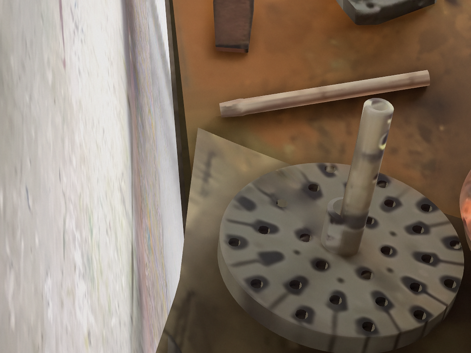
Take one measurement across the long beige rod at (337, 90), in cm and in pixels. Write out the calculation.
True span ≈ 13.6 cm
Endpoints: (220, 110), (429, 76)
Span in pixels = √((429 − 220)² + (110 − 76)²) = 212 px
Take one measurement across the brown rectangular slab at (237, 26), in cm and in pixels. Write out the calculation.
True span ≈ 2.5 cm
Endpoints: (214, 26), (251, 26)
Span in pixels = 251 − 214 = 37 px
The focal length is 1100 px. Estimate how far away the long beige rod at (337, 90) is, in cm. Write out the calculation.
Depth = focal length × true span / span in pixels = 1100 × 13.6 / 212 = 70.6 cm
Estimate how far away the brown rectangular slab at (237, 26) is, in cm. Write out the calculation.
Depth = focal length × true span / span in pixels = 1100 × 2.5 / 37 = 74.3 cm
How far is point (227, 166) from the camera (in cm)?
68.0
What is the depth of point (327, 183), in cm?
64.6
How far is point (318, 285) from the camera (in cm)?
58.4
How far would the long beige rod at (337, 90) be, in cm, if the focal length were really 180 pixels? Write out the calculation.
Depth = focal length × true span / span in pixels = 180 × 13.6 / 212 = 11.5 cm
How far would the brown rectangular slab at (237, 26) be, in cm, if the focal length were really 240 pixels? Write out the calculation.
Depth = focal length × true span / span in pixels = 240 × 2.5 / 37 = 16.2 cm
